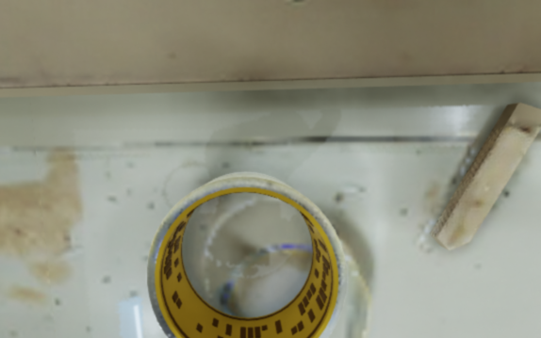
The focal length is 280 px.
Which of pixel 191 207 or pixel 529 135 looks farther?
pixel 529 135

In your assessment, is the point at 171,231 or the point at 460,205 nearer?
the point at 171,231

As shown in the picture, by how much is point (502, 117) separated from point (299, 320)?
15.1 cm

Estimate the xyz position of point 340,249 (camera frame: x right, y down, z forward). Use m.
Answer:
(0.029, 0.034, 0.118)

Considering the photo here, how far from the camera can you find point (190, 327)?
4.95 inches

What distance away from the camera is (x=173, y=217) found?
0.111 metres

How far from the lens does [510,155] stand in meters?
0.158

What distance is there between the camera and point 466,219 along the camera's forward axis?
15.9 cm

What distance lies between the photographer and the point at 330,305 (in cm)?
11.9

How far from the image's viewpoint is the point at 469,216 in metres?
0.159

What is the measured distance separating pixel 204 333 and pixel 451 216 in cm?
14.3

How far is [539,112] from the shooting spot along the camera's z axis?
6.20 inches

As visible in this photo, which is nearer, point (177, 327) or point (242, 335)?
point (177, 327)

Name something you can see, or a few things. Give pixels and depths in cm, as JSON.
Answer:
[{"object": "small wood offcut", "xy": [495, 169], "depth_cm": 15.8}, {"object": "tape roll", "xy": [303, 315], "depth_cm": 13.8}]

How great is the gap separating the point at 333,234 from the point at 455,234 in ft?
0.284

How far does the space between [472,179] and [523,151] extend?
0.095 feet

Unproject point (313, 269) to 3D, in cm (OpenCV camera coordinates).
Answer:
(2.3, 5.6, 15.3)

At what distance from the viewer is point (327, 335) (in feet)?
0.393
